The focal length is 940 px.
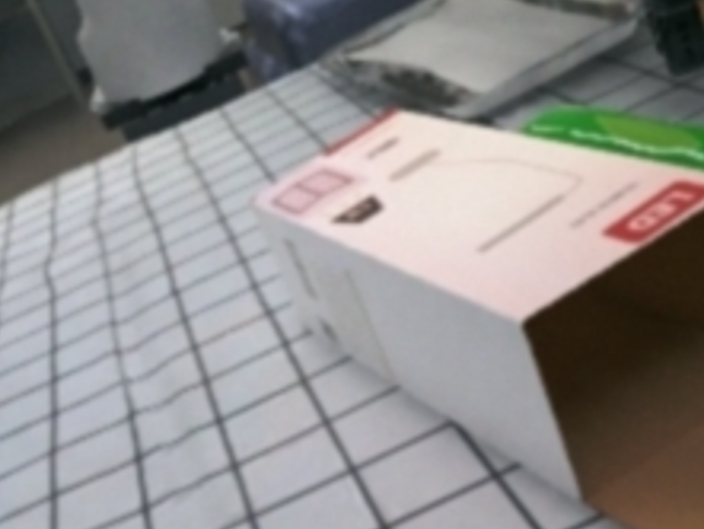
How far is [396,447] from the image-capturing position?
1.355 feet

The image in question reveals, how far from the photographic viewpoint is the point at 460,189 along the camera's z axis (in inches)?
15.97

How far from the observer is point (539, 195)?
380 millimetres

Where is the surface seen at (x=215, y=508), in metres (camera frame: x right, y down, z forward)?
(-0.061, 0.106, 0.415)

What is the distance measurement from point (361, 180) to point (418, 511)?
0.498 ft

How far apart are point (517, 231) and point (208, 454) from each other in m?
0.186

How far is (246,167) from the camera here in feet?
2.437

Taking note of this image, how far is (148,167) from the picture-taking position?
0.829 meters

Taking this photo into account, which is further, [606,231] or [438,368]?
[438,368]

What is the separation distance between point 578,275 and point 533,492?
0.299ft

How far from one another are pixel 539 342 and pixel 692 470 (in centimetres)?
10.0

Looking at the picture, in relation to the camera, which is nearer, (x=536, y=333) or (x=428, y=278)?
(x=428, y=278)

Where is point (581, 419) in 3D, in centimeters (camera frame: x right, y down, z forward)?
(8.6, 5.9, 39.0)

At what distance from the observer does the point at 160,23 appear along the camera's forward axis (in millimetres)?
954

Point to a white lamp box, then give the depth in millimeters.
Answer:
(635,326), 429 millimeters

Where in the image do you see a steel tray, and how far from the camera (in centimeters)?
[447, 94], 71.9 centimeters

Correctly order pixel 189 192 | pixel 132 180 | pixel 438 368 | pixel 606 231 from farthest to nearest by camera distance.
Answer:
pixel 132 180 > pixel 189 192 > pixel 438 368 > pixel 606 231

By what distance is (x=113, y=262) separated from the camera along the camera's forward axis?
2.215 feet

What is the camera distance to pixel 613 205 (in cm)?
35.8
